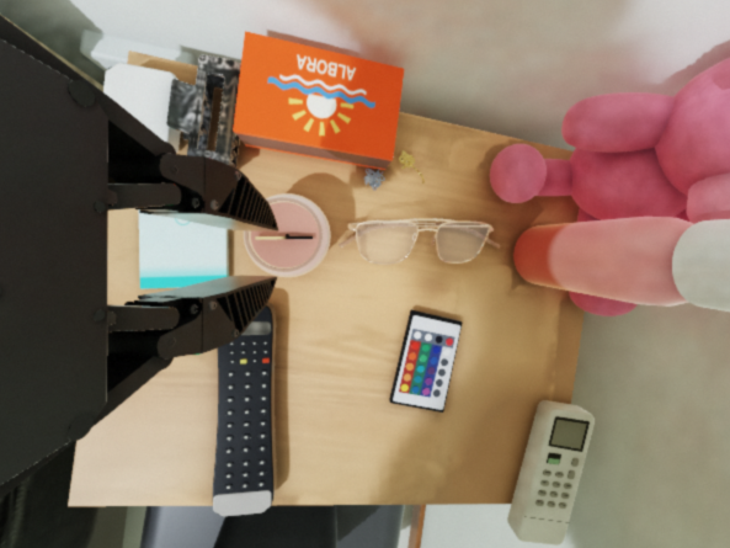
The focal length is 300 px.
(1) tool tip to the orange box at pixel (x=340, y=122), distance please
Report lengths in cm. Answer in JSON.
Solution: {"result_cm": 13.2}
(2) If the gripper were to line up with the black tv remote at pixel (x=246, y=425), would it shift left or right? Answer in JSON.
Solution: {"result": "left"}
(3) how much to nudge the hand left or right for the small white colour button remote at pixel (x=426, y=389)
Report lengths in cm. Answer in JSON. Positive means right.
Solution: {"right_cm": 10.1}
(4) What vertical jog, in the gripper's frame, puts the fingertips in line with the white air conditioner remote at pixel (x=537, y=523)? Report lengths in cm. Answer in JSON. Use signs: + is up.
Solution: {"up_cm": -27.7}
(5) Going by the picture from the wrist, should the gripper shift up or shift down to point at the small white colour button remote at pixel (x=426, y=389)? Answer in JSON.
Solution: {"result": "down"}
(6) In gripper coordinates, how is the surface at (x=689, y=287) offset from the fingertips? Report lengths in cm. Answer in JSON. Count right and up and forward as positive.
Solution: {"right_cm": 24.4, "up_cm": -1.9, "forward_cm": 2.0}
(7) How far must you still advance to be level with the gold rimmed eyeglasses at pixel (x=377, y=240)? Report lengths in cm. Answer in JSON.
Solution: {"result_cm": 11.0}
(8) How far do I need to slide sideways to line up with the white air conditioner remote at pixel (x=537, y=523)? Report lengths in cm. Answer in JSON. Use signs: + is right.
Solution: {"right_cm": 21.3}
